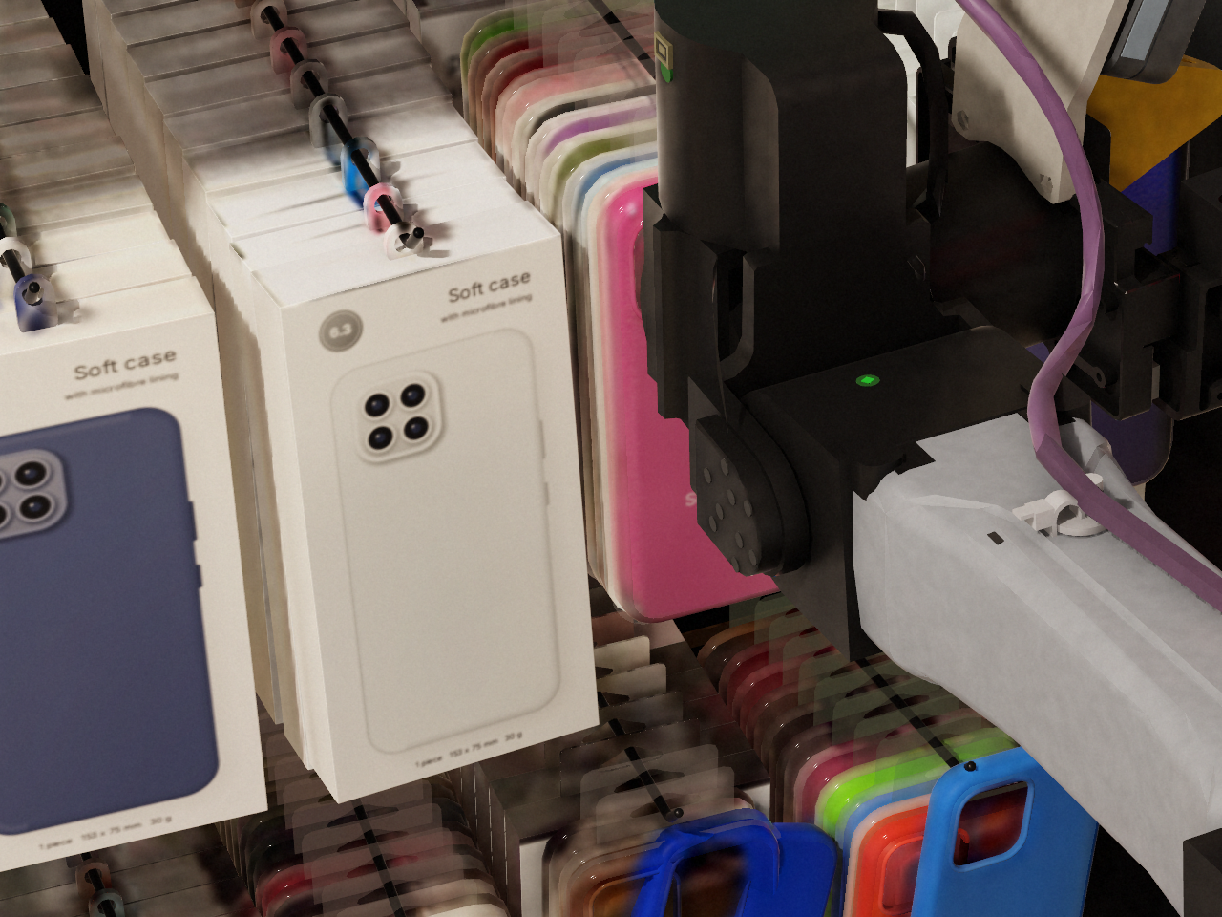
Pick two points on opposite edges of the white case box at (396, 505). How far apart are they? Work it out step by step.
Actual size ≈ 9.3 cm
Edge pixels: (280, 520), (580, 484)
Size in pixels = √((580 − 280)² + (520 − 484)²) = 302 px
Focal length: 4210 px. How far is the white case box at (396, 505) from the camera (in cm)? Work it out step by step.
Distance from the camera = focal length × actual size ÷ size in pixels = 4210 × 9.3 ÷ 302 = 129.6 cm
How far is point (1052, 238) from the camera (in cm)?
112.0
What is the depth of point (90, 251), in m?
1.257
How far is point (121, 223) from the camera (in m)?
1.271
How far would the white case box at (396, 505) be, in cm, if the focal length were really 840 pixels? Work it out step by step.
Distance from the camera = focal length × actual size ÷ size in pixels = 840 × 9.3 ÷ 302 = 25.9 cm
